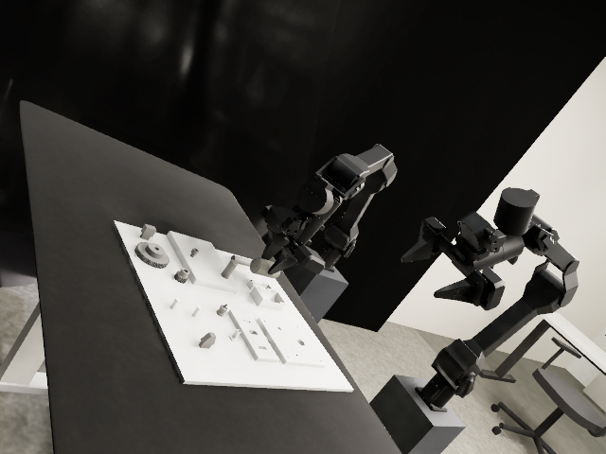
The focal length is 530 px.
- At what distance from the camera does the large grey gear at 151,254 appear?
[A] 171 centimeters
[B] 91 centimeters
- [B]
- the spot at pixel 248,236 or the spot at pixel 198,390 nearer to camera
[A] the spot at pixel 248,236
[B] the spot at pixel 198,390
- [B]
- Say the depth of the spot at pixel 206,361.
[A] 77 centimeters
[B] 38 centimeters
- [A]
- What's the z-distance of the spot at pixel 222,264 from the camera?
[A] 105 centimeters
[B] 190 centimeters
[C] 58 centimeters
- [A]
- How far is the spot at pixel 231,384 from me, looking through this camera?
[A] 77 centimeters
[B] 53 centimeters
[C] 111 centimeters
- [A]
- Verify: the spot at pixel 49,360 has smaller depth from the camera than the spot at pixel 56,130.
[A] Yes
[B] No
- [A]
